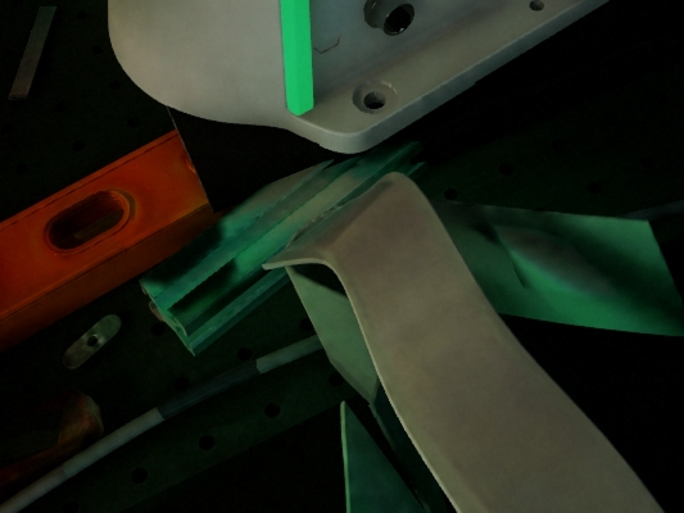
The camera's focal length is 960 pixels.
Of the small oblong metal plate located at (77, 358) and the point at (493, 339), nearest the camera position is the point at (493, 339).
The real-world distance between the metal strip located at (31, 67) and the small oblong metal plate located at (77, 358) is approximately 6 inches.
Looking through the camera, the metal strip located at (31, 67) is about 17 inches away.
The point at (116, 222) sits deeper in the scene than the point at (560, 319), by 2 inches.
The camera is separated from the point at (615, 175) by 15 inches.
